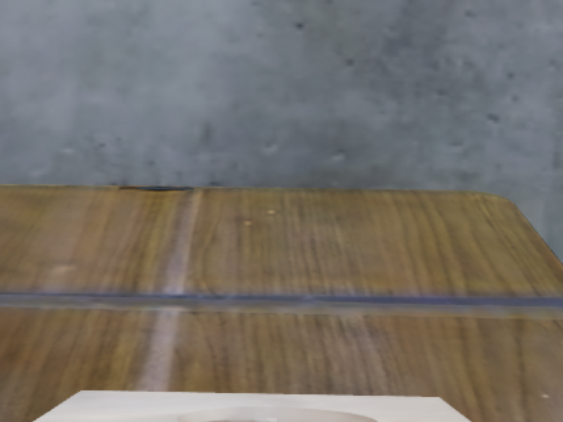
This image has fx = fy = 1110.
How far does the point at 328,153 lie from the point of view of this shot in centimeters?
79.7 centimetres
Do you think the point at 126,413 or the point at 231,72 is closer to the camera?
The point at 126,413
From the camera's point of view, which is nearer: the point at 557,299 or the point at 76,193?
The point at 557,299
What's the camera depth reading for the point at 230,342 in centimeters?
53.0 centimetres
Looking at this photo, what's the depth of the point at 546,8 in centimeters?
76.7 centimetres
